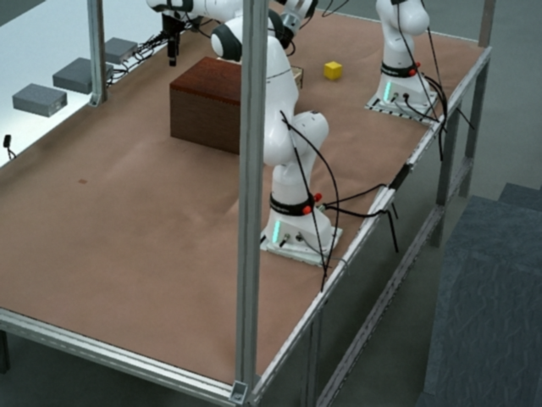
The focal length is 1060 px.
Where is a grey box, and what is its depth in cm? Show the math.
Pixel: (30, 93)
Edges: (14, 94), (65, 106)
Apparent size = √((65 − 14)² + (106 − 94)²) = 52 px
Actual size ≈ 18.7 cm
Depth = focal length × actual size ÷ apparent size = 1060 × 18.7 ÷ 52 = 381.2 cm
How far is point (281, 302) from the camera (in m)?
2.968
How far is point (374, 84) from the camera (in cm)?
417.0
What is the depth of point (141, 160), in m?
3.605
